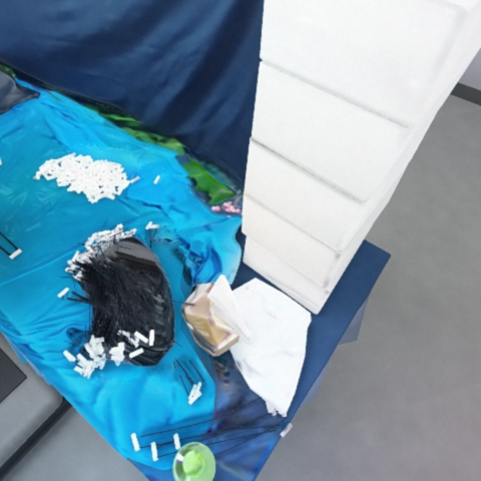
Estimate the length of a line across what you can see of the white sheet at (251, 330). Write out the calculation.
Physical span ≈ 23.9 cm
Endpoints: (207, 297), (301, 368)
Apparent span = sqrt((301 - 207)^2 + (368 - 297)^2) = 118 px
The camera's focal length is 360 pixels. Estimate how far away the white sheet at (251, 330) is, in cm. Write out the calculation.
Distance from the camera = focal length * physical span / apparent span = 360 * 23.9 / 118 = 72.9 cm
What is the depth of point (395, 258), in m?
1.80
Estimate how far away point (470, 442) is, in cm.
134.1
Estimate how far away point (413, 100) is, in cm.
38.7
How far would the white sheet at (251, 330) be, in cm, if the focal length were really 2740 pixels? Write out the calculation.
Distance from the camera = focal length * physical span / apparent span = 2740 * 23.9 / 118 = 555.0 cm
